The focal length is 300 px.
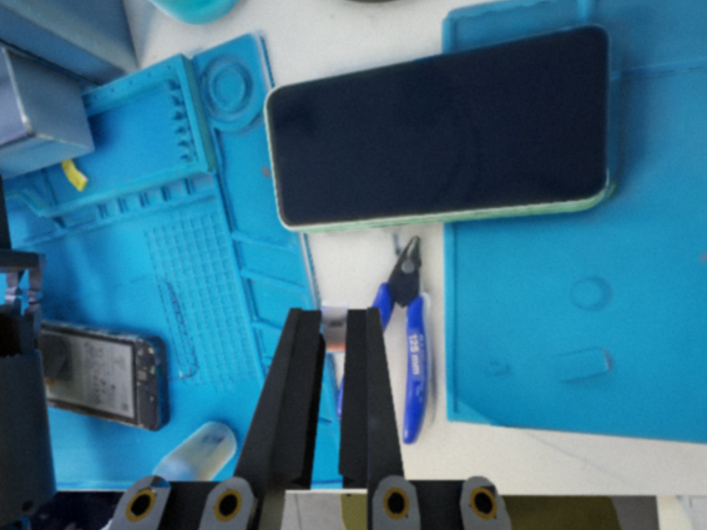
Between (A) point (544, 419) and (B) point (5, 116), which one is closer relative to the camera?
(A) point (544, 419)

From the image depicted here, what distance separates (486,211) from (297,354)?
11.2 cm

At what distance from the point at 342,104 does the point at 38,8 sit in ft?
0.52

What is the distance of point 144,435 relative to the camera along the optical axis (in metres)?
0.25

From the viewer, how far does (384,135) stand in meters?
0.15

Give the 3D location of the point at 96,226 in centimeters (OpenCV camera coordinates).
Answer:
(-19.0, -2.8, 23.4)

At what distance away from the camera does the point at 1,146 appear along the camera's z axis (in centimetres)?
18.7

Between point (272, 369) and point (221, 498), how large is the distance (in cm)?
3.5

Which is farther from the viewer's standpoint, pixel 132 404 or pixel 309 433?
pixel 132 404

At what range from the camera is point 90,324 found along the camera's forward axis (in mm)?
248

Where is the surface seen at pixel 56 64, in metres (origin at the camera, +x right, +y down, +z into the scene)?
(-0.178, -0.120, 0.195)

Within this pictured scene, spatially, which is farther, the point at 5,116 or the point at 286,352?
the point at 5,116

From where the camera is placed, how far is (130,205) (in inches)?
8.92

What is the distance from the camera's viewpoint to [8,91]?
0.731 feet

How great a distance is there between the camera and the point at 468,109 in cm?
14.4

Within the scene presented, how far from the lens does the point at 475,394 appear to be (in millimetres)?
177

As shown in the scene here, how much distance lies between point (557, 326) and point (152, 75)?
286mm
